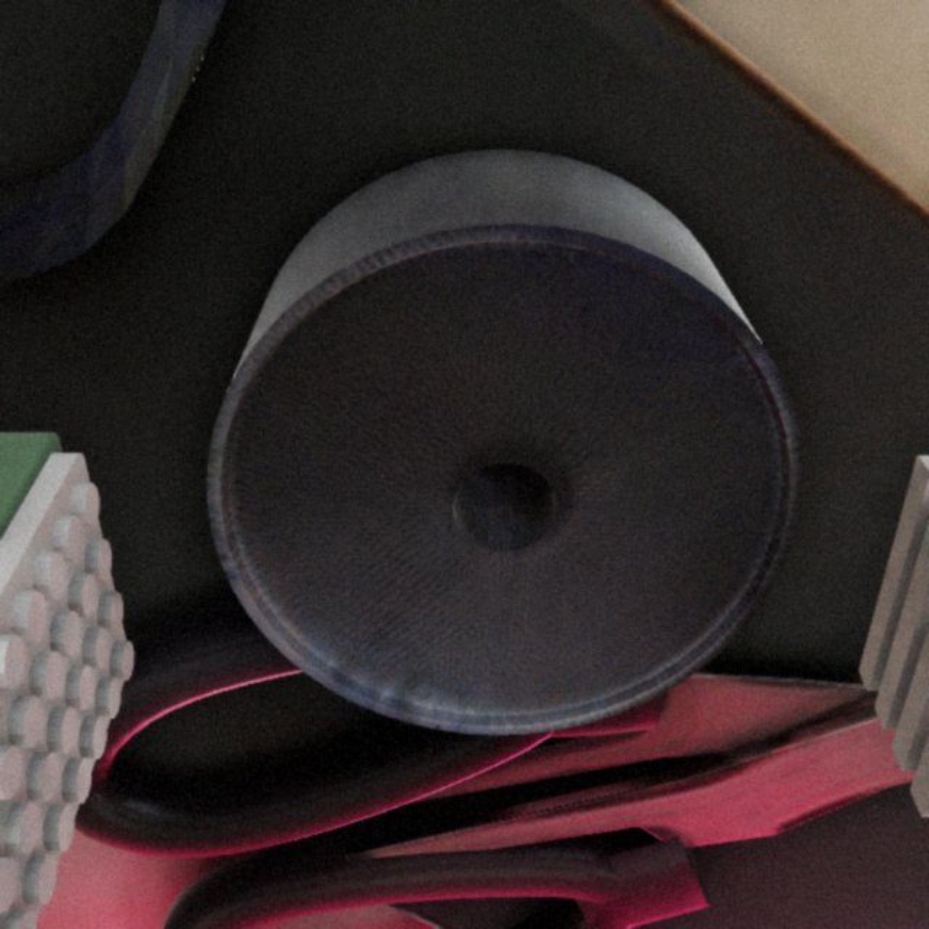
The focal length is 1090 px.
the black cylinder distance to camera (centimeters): 9.0
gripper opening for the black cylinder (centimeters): 5.0
